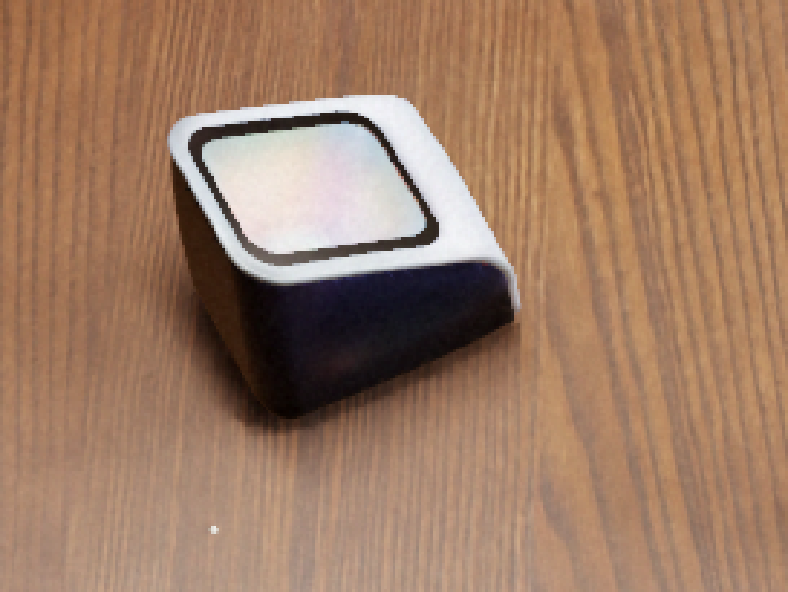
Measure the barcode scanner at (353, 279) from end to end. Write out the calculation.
Actual size ≈ 11.2 cm
Opposite edges: (267, 107), (401, 375)
Size in the image = sqrt((401 - 267)^2 + (375 - 107)^2) = 300 px
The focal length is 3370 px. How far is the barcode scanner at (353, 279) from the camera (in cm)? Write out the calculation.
Depth = focal length * actual size / size in the image = 3370 * 11.2 / 300 = 125.8 cm
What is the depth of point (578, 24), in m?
1.396
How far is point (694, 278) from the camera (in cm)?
132.2
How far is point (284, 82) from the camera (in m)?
1.372
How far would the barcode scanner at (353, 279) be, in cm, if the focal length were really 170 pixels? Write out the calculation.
Depth = focal length * actual size / size in the image = 170 * 11.2 / 300 = 6.3 cm
